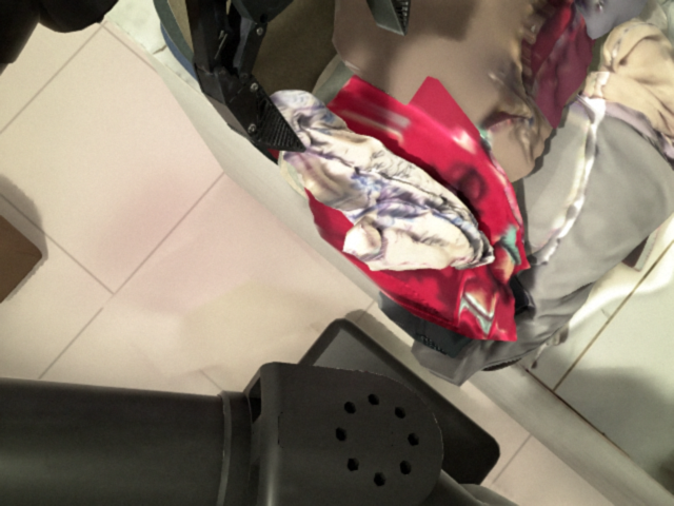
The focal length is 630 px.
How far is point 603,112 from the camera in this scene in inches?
21.99

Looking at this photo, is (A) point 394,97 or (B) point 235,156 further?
(B) point 235,156

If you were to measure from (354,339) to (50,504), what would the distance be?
1.352 metres

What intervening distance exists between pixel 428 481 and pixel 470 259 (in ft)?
0.678

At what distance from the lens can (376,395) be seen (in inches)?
14.93

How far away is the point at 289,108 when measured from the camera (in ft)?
1.668

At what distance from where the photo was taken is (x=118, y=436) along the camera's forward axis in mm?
345

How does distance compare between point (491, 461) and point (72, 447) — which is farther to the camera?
point (491, 461)

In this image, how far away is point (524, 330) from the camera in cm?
62.6

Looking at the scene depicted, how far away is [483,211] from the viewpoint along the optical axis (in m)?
0.535

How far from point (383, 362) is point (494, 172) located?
3.881 feet

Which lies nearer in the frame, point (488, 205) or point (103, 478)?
point (103, 478)

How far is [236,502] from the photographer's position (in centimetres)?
35.6

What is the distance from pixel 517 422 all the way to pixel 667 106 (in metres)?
1.447

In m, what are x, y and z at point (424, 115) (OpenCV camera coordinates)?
(0.076, -0.119, 0.542)

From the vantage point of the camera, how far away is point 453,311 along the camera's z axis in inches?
21.48

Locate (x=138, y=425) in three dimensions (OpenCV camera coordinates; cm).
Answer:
(-11.2, 9.7, 35.3)
